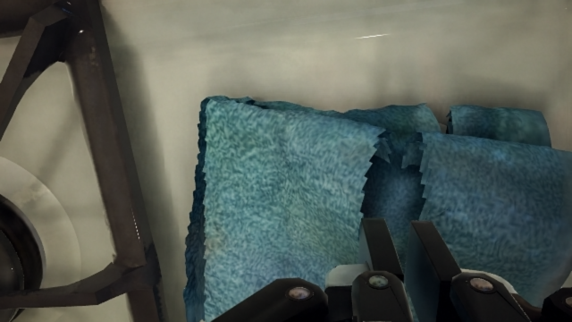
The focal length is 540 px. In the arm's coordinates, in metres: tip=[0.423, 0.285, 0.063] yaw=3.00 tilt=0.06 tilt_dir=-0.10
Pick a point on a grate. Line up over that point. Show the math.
Grate: pixel (138, 268)
Going straight down, the gripper lands at: (381, 188)
Gap right in the image ≈ -0.107 m
Gap up in the image ≈ -0.046 m
Image right, in the arm's axes = (cos(yaw), sin(yaw)) = (cos(3.00), sin(3.00)) = (-0.990, 0.141)
Image up, in the arm's axes = (-sin(yaw), cos(yaw)) = (-0.141, -0.990)
Move = gap right × image right + gap up × image up = -0.107 × (-0.990, 0.141) + (-0.046) × (-0.141, -0.990) = (0.112, 0.030) m
Goal = tip + move = (0.423, 0.285) + (0.112, 0.030) = (0.535, 0.315) m
Length of the move = √(0.112² + 0.030²) = 0.116 m
Already lined up (within 0.02 m)? 0.116 ≥ 0.02, so no
